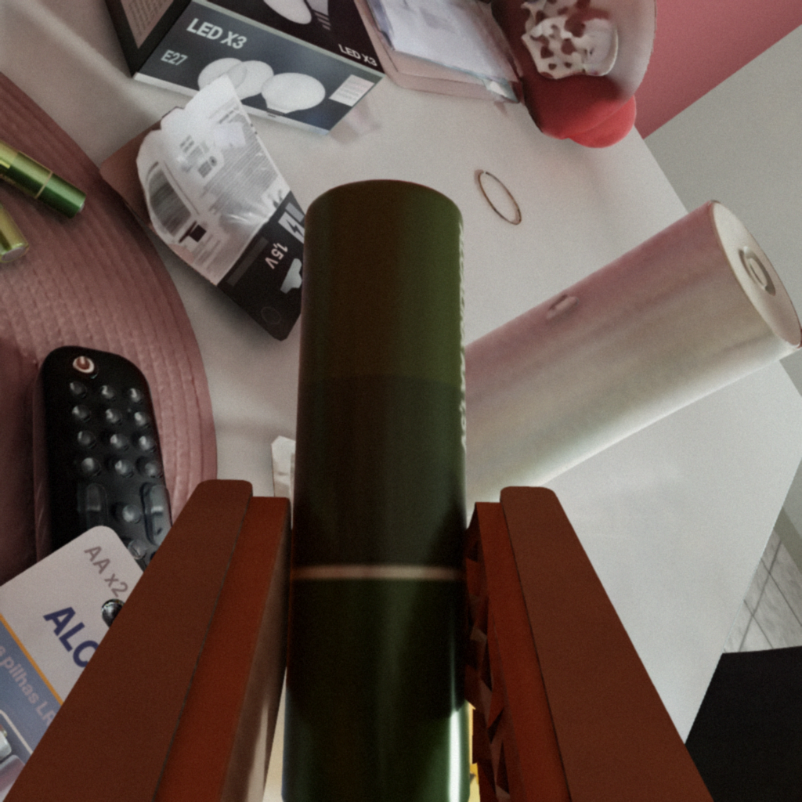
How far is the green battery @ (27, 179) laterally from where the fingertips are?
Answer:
Estimate: 0.156 meters to the left.
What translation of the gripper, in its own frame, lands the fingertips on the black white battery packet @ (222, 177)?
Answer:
It's 0.088 meters to the left, 0.025 meters down and 0.381 meters forward.
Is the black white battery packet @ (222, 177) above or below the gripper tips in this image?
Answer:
The black white battery packet @ (222, 177) appears above the gripper tips in the image.
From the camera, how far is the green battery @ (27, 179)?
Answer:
I'd say 0.350 meters.
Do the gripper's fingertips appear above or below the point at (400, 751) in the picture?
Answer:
The gripper's fingertips appear above the point at (400, 751) in the picture.
